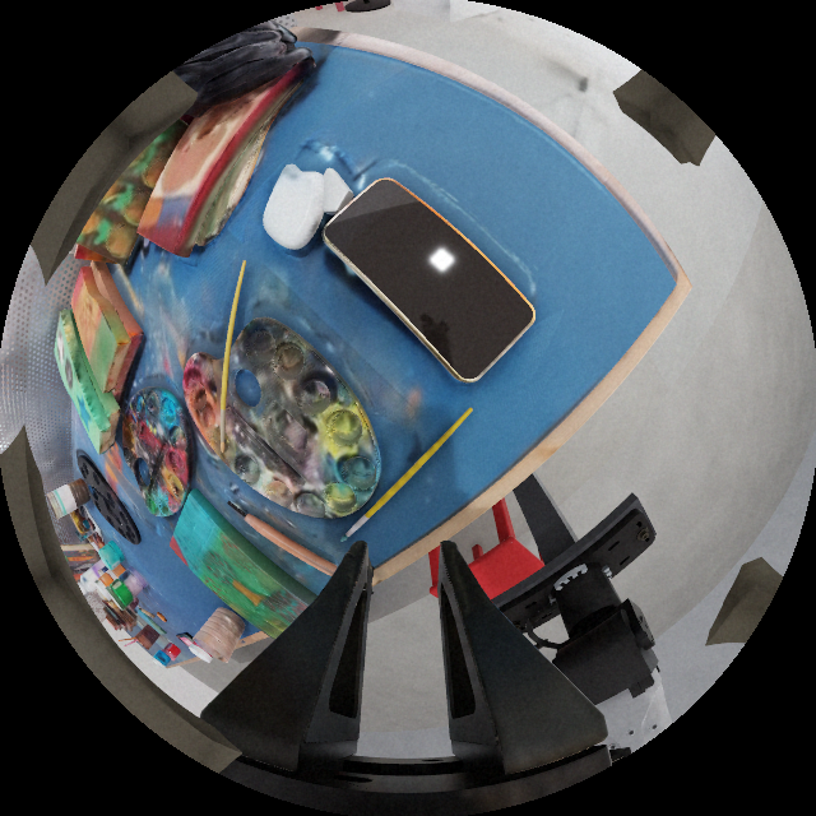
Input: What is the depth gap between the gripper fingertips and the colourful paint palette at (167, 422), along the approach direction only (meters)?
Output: Approximately 0.14 m
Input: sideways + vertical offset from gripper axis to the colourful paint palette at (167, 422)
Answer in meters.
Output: Left 0.26 m; down 0.03 m
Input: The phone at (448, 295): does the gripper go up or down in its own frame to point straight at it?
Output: Up
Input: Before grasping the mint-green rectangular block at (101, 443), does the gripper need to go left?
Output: Yes
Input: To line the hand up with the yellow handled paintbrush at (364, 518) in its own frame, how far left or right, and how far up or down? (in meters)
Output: Left 0.04 m; down 0.10 m
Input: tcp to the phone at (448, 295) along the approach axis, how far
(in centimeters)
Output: Approximately 13 cm
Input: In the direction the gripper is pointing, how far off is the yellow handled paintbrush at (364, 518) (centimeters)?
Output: Approximately 11 cm
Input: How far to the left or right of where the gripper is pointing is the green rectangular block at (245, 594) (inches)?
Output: Left 8 in
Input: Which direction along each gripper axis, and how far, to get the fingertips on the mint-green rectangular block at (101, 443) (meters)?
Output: Left 0.37 m; down 0.04 m; forward 0.10 m
